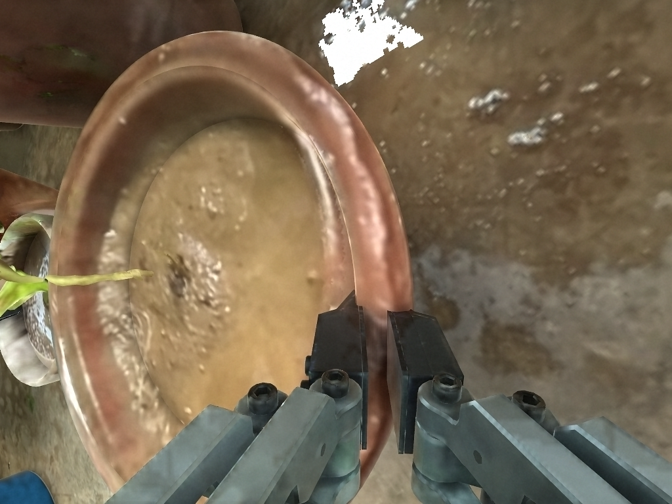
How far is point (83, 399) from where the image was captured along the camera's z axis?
196 millimetres

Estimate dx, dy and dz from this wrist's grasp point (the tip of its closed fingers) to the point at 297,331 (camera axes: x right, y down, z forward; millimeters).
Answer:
(-29, 19, 27)

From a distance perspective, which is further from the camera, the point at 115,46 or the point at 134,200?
the point at 115,46

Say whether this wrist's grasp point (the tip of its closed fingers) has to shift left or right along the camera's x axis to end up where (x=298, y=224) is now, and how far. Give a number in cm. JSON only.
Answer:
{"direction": "left", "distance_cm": 2.9}

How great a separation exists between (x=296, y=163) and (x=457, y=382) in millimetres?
123

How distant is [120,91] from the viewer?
6.91 inches

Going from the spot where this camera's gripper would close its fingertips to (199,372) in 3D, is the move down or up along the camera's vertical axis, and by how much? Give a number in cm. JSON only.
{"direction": "down", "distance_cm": 4.8}

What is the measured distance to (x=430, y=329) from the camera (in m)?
0.093

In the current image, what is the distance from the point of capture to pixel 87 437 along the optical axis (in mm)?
190

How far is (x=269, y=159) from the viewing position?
17.3 centimetres

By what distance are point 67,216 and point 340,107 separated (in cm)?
17.6

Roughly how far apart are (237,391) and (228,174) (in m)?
0.109

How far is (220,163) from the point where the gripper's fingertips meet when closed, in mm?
108

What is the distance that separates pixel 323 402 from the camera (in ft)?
0.182

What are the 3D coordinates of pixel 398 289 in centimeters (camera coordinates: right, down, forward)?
(1.8, 1.1, 10.5)

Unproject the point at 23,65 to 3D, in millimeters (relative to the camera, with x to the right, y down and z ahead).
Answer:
(-181, -108, 213)

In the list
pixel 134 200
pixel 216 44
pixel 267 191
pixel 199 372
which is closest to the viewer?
pixel 216 44

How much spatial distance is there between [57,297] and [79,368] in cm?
4.1

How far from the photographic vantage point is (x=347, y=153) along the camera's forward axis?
0.370 feet

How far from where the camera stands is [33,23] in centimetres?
20.1

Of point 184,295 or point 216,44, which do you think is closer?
point 216,44

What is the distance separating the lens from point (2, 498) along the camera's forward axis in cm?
51.0

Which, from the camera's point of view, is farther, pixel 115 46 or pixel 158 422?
pixel 115 46

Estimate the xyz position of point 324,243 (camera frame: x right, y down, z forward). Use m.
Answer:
(-0.005, -0.004, 0.157)

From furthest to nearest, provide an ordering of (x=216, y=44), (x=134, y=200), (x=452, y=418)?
1. (x=134, y=200)
2. (x=216, y=44)
3. (x=452, y=418)

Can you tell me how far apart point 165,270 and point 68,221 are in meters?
0.058

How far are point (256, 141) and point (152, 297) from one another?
0.377ft
